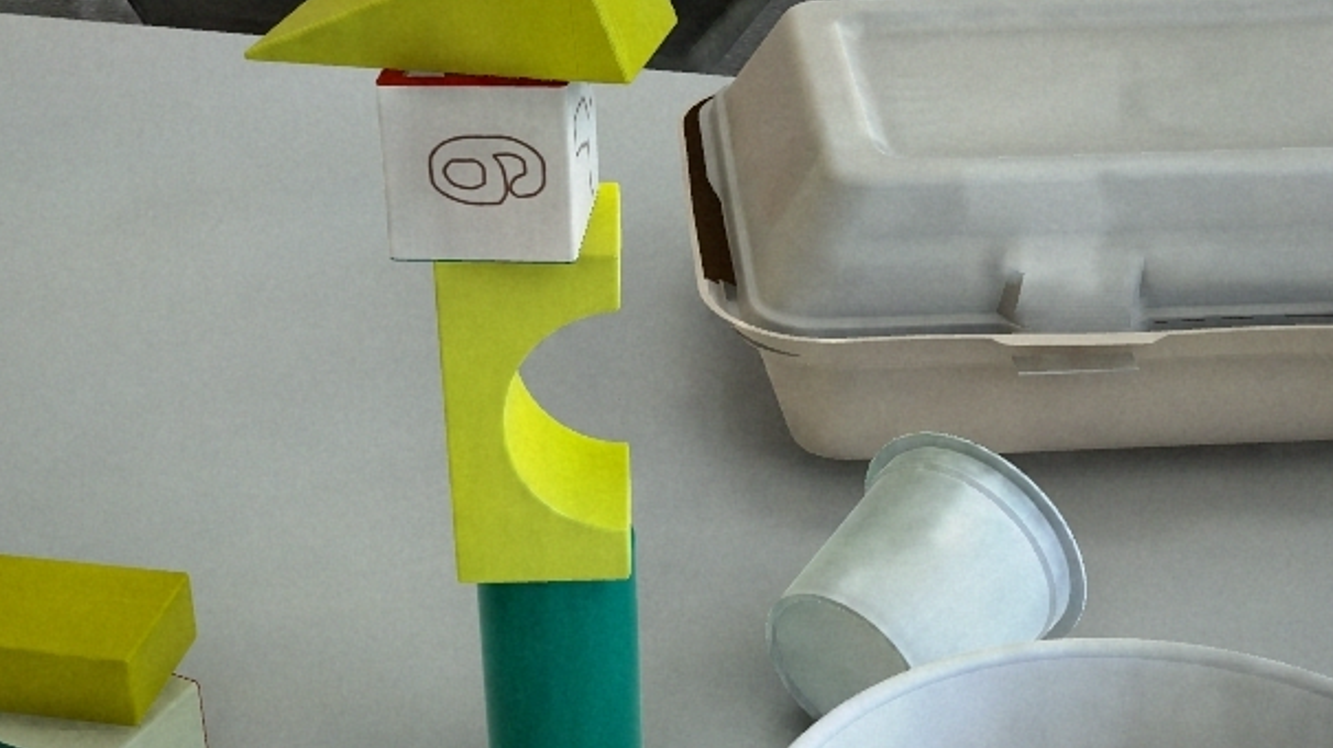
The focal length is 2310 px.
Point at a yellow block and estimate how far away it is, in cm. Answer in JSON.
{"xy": [529, 1], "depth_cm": 34.4}
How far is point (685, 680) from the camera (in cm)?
46.5
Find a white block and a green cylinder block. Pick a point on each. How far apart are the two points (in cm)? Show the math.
White block: at (504, 201), depth: about 35.7 cm
Green cylinder block: at (581, 707), depth: about 40.2 cm
Gap in the image plane: about 8.8 cm
Depth gap = 40.2 - 35.7 = 4.5 cm
Distance = sqrt(gap in the image plane^2 + depth gap^2) = sqrt(8.8^2 + 4.5^2) = 9.9 cm
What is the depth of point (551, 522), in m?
0.38
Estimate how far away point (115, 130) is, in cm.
74.8
